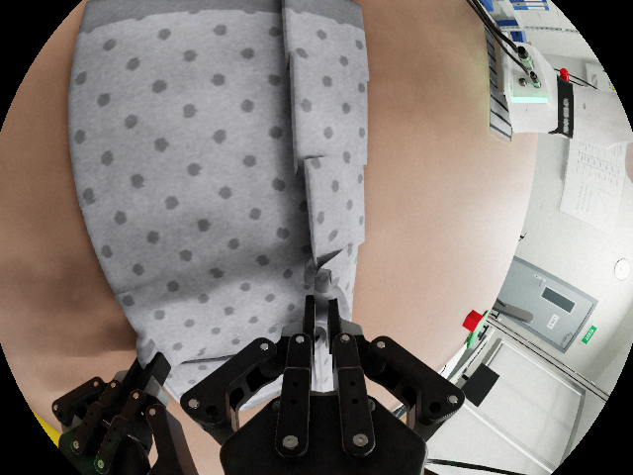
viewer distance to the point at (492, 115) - 300 millimeters
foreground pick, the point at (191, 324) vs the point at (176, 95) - The point at (176, 95)
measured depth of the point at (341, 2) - 107 millimeters
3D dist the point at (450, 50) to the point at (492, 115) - 190 millimeters
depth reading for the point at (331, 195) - 155 millimeters
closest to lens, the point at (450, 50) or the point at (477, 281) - The point at (450, 50)
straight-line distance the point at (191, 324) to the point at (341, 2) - 272 millimeters
